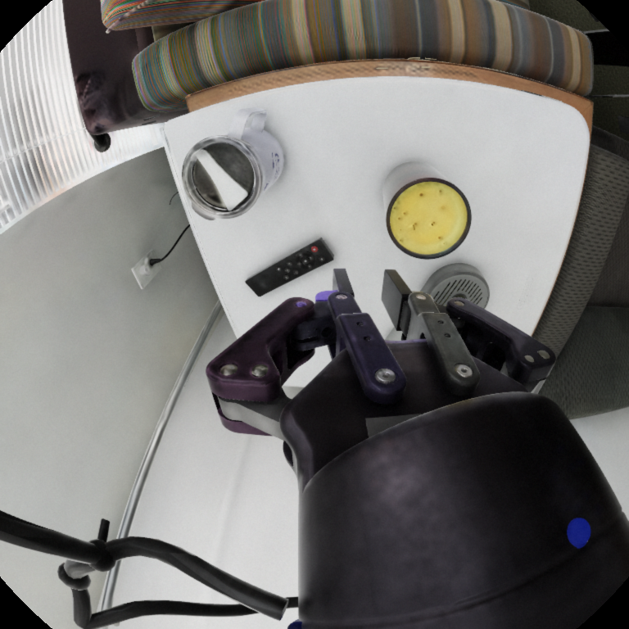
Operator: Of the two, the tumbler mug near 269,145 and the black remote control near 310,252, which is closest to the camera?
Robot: The closer one is the tumbler mug.
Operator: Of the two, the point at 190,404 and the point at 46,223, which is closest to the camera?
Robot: The closer one is the point at 46,223.
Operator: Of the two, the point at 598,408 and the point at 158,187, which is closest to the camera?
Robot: The closer one is the point at 598,408.
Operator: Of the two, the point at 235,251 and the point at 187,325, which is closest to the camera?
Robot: The closer one is the point at 235,251.
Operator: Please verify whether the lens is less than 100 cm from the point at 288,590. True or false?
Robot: true
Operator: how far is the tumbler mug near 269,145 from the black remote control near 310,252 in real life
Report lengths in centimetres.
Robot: Looks like 16.7 cm.
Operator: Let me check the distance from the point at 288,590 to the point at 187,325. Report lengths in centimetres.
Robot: About 95.1 cm, straight-line.
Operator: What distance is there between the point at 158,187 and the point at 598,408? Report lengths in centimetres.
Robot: 149.6 cm or so.
